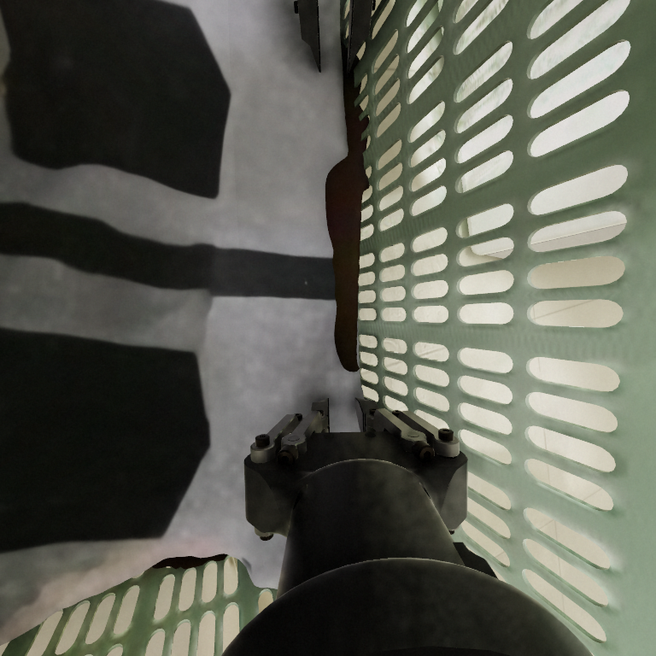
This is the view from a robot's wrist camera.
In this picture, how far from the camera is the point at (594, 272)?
Looks like 52.5cm.
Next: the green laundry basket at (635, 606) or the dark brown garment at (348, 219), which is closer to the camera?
The green laundry basket, it seems.
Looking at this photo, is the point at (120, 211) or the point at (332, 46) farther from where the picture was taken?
My answer is the point at (332, 46).
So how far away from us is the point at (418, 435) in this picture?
About 12.0cm from the camera.
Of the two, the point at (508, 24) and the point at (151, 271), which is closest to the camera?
The point at (508, 24) is closest.
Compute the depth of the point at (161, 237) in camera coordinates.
I'd estimate 18.7cm.
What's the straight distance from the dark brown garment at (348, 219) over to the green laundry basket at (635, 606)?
Somewhere around 22.6cm.
